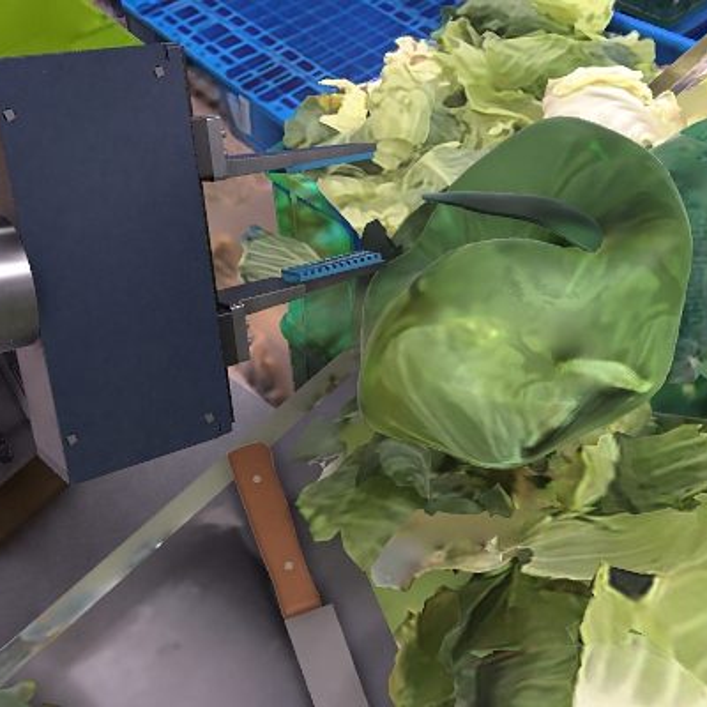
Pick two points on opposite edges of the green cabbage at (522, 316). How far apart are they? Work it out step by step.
Physical span ≈ 18.2 cm
Edge pixels: (473, 464), (588, 120)
Apparent span = sqrt((588 - 473)^2 + (464 - 120)^2) = 363 px
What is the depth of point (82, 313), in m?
0.343
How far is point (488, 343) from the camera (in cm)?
39.9
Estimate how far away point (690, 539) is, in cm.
40.4
